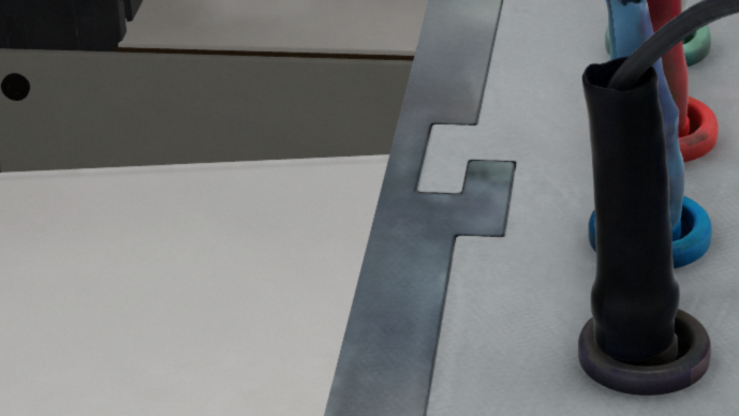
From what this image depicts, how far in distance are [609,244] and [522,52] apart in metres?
0.07

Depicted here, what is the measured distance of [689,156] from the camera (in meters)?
0.27

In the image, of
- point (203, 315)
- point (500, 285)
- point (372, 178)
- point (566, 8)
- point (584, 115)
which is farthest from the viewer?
point (372, 178)

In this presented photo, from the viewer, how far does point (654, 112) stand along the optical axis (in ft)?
0.72

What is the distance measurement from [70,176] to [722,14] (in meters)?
0.27

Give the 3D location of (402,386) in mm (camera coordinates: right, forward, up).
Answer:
(3, 234, -18)

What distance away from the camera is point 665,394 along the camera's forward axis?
0.23m

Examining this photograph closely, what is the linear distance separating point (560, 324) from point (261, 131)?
41.0cm

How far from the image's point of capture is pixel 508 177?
26.8 centimetres

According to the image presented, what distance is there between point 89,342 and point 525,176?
156 mm

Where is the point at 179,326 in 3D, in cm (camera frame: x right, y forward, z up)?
(-3.4, 41.0, -2.1)

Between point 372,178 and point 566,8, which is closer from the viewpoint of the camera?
point 566,8

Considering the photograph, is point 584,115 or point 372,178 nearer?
point 584,115

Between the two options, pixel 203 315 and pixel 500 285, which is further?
pixel 203 315

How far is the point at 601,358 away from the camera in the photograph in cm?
23.3

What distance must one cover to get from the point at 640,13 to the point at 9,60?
0.43 meters

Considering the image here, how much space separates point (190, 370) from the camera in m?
0.40

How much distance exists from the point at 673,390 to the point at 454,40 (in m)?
0.08

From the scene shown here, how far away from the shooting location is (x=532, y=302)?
9.69 inches

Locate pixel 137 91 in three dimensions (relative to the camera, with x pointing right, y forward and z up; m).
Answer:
(-0.065, 0.647, 0.033)

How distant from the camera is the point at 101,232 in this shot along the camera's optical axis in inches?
17.27

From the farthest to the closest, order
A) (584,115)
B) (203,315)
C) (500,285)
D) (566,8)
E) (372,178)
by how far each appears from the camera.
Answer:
(372,178), (203,315), (566,8), (584,115), (500,285)

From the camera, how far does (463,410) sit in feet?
0.76
